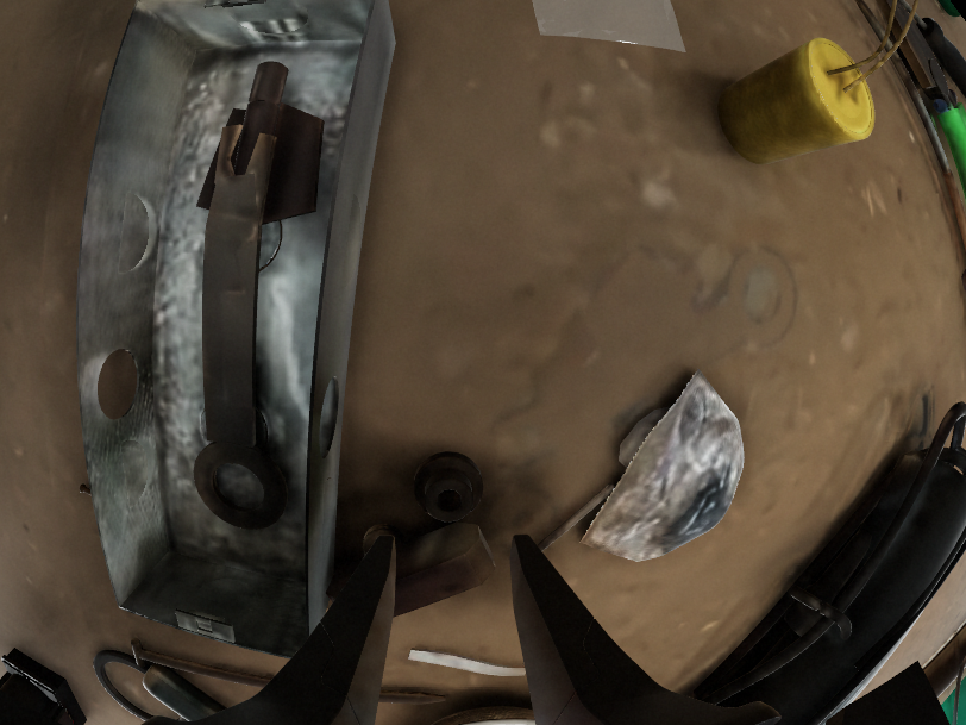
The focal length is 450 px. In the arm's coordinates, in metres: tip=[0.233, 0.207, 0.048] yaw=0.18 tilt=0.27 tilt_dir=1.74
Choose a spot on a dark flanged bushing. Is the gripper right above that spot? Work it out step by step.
Dark flanged bushing: at (445, 463)
Where the gripper would land: (448, 478)
Gap right in the picture ≈ -0.002 m
Gap up in the picture ≈ 0.008 m
Picture right, in the arm's axes = (cos(yaw), sin(yaw)) = (cos(0.18), sin(0.18)) = (0.984, 0.179)
Picture up, in the arm's axes = (-sin(yaw), cos(yaw)) = (-0.179, 0.984)
Move = gap right × picture right + gap up × picture up = -0.002 × (0.984, 0.179) + 0.008 × (-0.179, 0.984) = (-0.003, 0.008) m
Target = tip + move = (0.233, 0.207) + (-0.003, 0.008) = (0.230, 0.215) m
Distance to move = √((-0.003)² + 0.008²) = 0.009 m
Lined up (within 0.02 m)? 0.009 < 0.02, so yes
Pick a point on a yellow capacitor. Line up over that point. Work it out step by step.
Yellow capacitor: at (804, 116)
Where the gripper would land: (448, 478)
Gap right in the picture ≈ 0.109 m
Gap up in the picture ≈ 0.133 m
Picture right, in the arm's axes = (cos(yaw), sin(yaw)) = (cos(0.18), sin(0.18)) = (0.984, 0.179)
Picture up, in the arm's axes = (-sin(yaw), cos(yaw)) = (-0.179, 0.984)
Move = gap right × picture right + gap up × picture up = 0.109 × (0.984, 0.179) + 0.133 × (-0.179, 0.984) = (0.083, 0.150) m
Target = tip + move = (0.233, 0.207) + (0.083, 0.150) = (0.316, 0.357) m
Distance to move = √(0.083² + 0.150²) = 0.171 m
Lined up before the move (within 0.02 m)? 0.171 ≥ 0.02, so no
